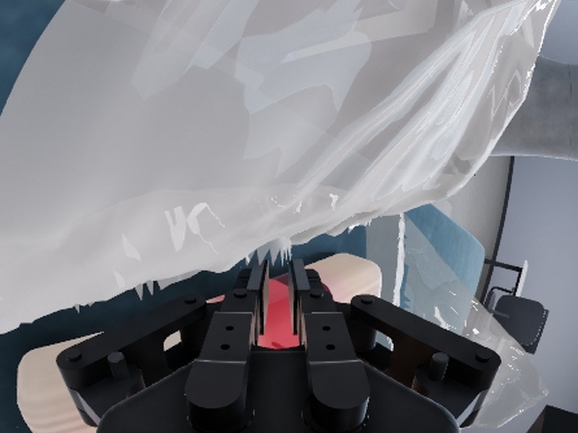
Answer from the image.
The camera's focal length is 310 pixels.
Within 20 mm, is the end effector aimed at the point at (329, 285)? no
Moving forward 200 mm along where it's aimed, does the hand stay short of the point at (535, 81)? no
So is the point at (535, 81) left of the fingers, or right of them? right
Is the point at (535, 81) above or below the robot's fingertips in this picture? above
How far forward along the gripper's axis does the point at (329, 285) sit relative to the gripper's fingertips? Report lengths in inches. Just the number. 0.9
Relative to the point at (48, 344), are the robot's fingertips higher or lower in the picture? higher
